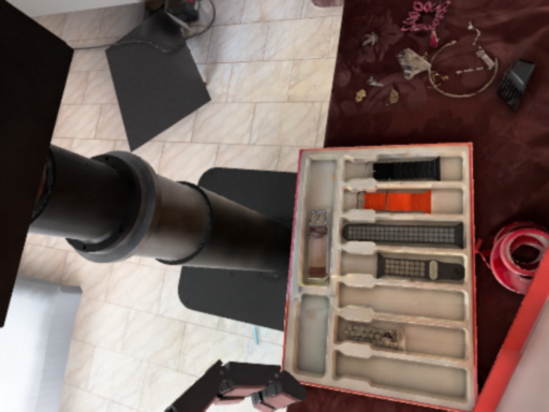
distance camera to the red-edged compartment box located at (430, 315): 46.0 centimeters
depth of the brown leather watch band located at (314, 241): 52.2 centimeters
the pink jewelry located at (432, 39) distance to camera: 51.6 centimeters
closer to camera (the red roll located at (496, 266) vs the spot at pixel (176, 61)): the red roll located at (496, 266)
the long dark watch band located at (412, 237) ↔ the spot at pixel (465, 127) distance: 16.6 centimeters
more remote of the spot at pixel (376, 351) and the spot at pixel (423, 2): the spot at pixel (423, 2)
